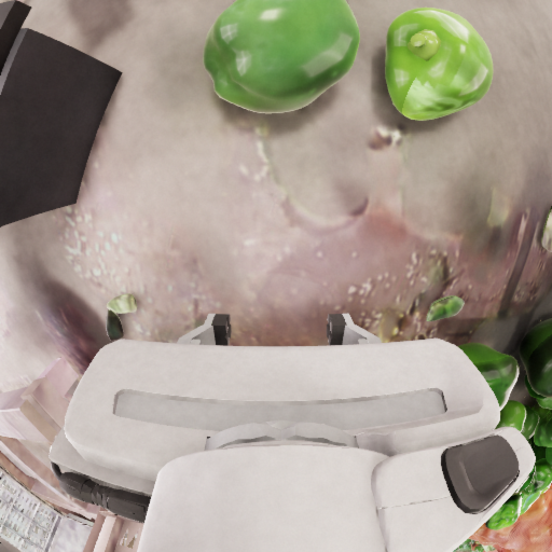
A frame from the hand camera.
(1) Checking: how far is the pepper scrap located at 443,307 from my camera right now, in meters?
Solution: 0.254
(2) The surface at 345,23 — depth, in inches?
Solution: 4.4
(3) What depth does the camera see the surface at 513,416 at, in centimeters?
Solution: 29.6
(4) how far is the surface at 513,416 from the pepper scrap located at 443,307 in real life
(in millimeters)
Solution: 315
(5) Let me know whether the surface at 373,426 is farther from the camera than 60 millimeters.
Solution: yes
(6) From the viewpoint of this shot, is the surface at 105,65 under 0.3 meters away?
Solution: yes
